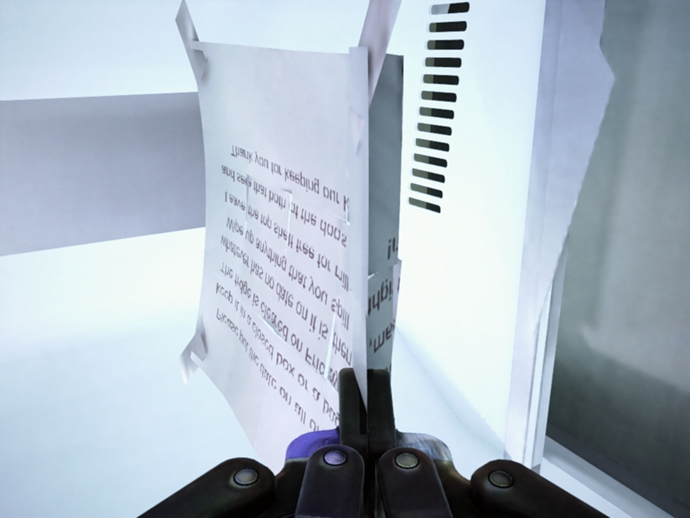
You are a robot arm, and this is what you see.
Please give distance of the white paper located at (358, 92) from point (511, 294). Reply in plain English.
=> I get 0.428 m.
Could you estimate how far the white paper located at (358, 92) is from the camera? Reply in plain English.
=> Around 0.146 m.
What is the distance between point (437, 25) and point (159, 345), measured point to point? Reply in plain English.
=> Around 0.591 m.
